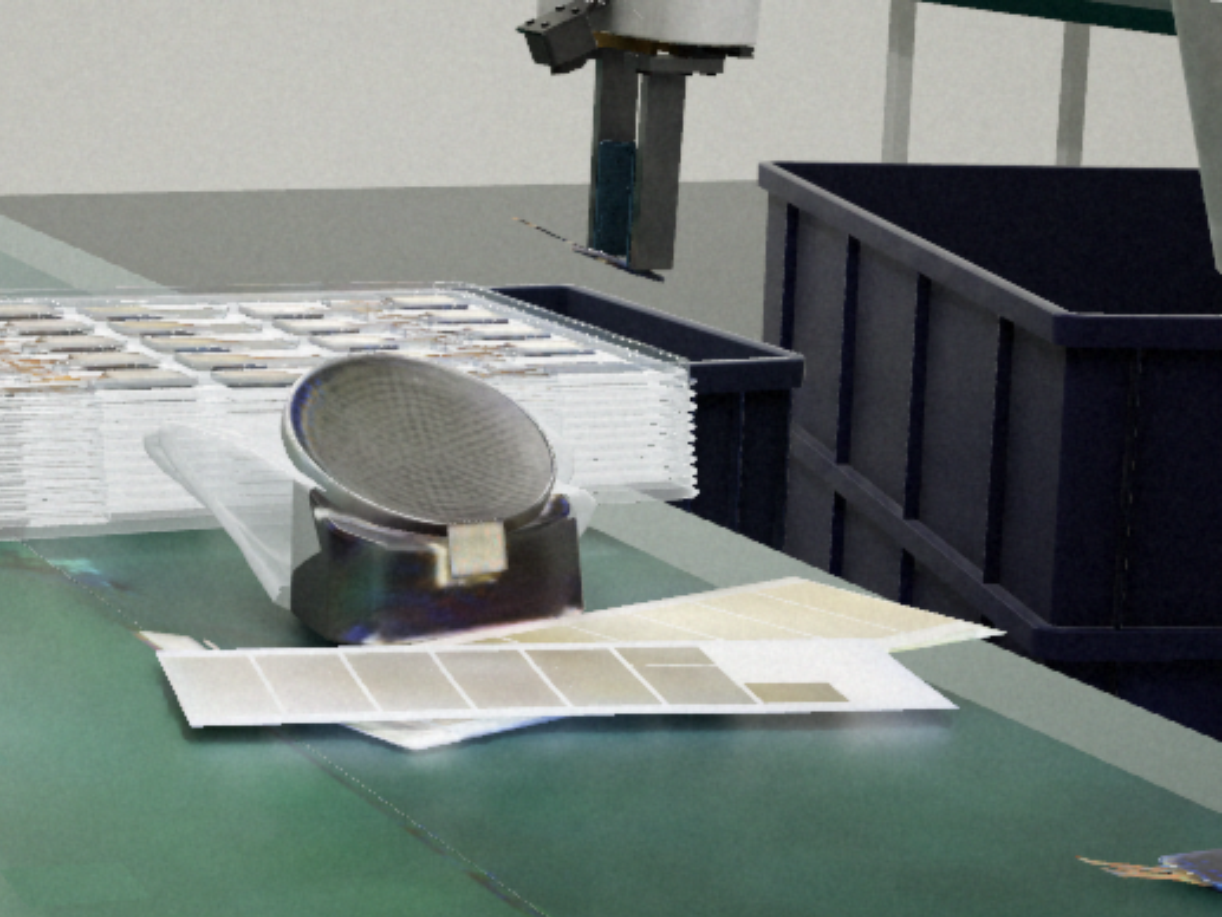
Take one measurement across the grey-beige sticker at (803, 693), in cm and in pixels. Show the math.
Actual size ≈ 3.3 cm
Opposite edges: (754, 693), (841, 693)
Size in pixels = 841 - 754 = 87 px
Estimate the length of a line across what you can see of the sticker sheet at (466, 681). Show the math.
Actual size ≈ 28.1 cm
Opposite edges: (172, 688), (909, 672)
Size in pixels = √((909 - 172)² + (688 - 672)²) = 737 px
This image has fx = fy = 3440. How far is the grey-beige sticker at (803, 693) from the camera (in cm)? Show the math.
Distance from the camera = focal length × actual size / size in pixels = 3440 × 3.3 / 87 = 130.5 cm
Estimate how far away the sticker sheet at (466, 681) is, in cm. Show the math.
Distance from the camera = focal length × actual size / size in pixels = 3440 × 28.1 / 737 = 131.2 cm
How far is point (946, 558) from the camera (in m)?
2.763
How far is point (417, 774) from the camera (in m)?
1.176
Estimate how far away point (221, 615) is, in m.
1.387
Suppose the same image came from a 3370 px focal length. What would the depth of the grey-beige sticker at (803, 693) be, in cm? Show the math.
Distance from the camera = focal length × actual size / size in pixels = 3370 × 3.3 / 87 = 127.8 cm
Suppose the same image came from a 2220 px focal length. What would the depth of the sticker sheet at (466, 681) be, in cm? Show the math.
Distance from the camera = focal length × actual size / size in pixels = 2220 × 28.1 / 737 = 84.6 cm
